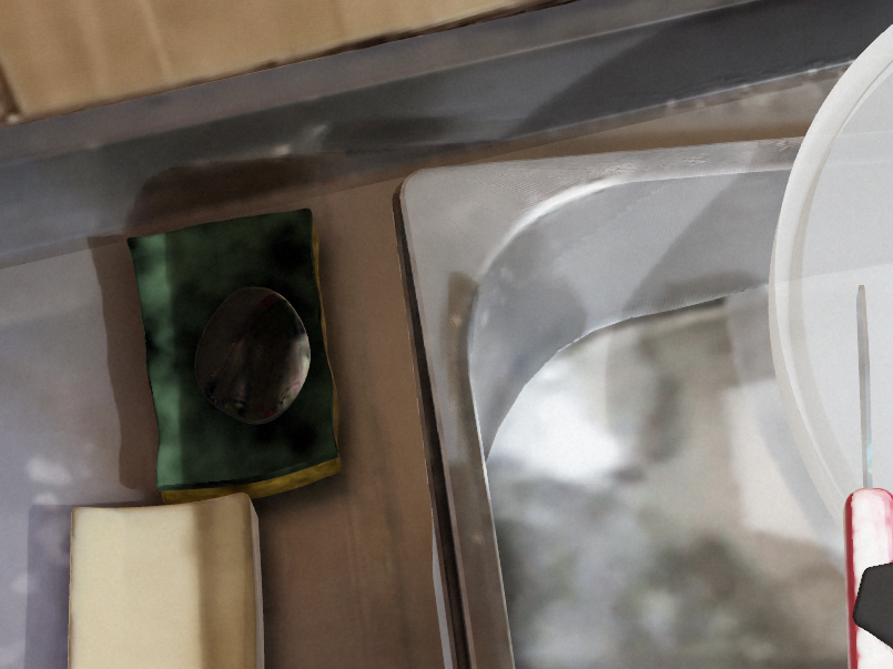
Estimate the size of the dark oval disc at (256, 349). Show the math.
Real size ≈ 4.6 cm
Endpoints: (225, 413), (283, 297)
Size in pixels = √((283 - 225)² + (413 - 297)²) = 130 px
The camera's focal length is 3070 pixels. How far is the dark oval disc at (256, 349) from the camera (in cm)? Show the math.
Distance = focal length · real size / size in pixels = 3070 · 4.6 / 130 = 108.6 cm
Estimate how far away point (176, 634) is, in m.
1.021
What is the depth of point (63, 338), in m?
1.091
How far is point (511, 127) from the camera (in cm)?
111.0
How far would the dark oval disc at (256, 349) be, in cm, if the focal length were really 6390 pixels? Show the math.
Distance = focal length · real size / size in pixels = 6390 · 4.6 / 130 = 226.1 cm
